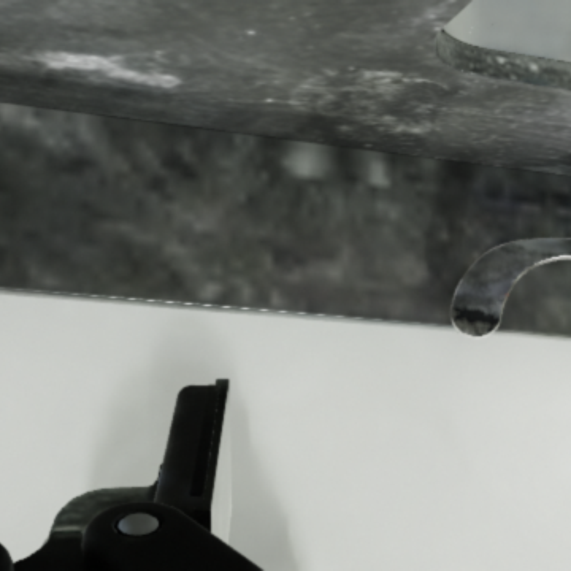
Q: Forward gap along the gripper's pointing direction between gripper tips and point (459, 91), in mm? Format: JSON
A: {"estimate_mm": 368}
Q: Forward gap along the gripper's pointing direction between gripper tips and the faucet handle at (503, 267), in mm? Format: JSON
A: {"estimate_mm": 401}
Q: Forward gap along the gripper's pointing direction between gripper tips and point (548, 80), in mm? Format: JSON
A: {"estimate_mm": 362}
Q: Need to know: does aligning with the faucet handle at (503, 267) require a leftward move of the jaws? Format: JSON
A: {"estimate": false}
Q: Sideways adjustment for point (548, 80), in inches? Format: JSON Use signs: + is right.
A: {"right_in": 3.6}
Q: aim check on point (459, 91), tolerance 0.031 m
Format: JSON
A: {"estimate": false}
